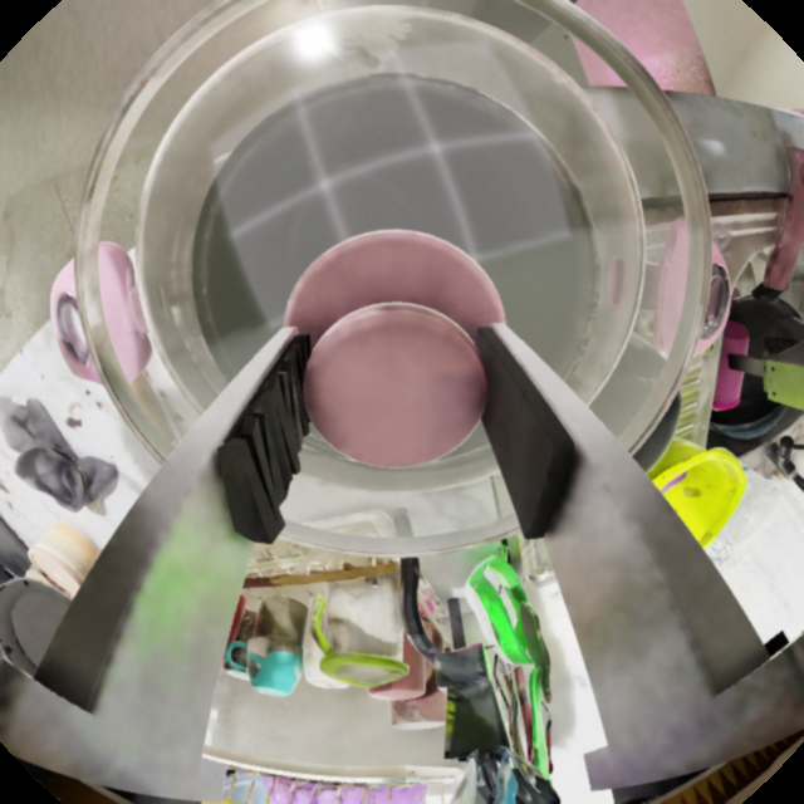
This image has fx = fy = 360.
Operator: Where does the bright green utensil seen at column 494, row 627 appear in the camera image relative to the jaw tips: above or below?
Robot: In the camera image, the bright green utensil seen at column 494, row 627 is below the jaw tips.
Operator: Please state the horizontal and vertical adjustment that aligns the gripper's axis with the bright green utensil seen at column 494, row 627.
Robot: It's 93 mm to the right and 300 mm down.
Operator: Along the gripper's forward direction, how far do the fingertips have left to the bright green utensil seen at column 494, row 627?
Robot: Around 64 mm forward.
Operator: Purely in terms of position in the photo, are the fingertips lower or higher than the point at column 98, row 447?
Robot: In the photo, the fingertips appear higher than the point at column 98, row 447.
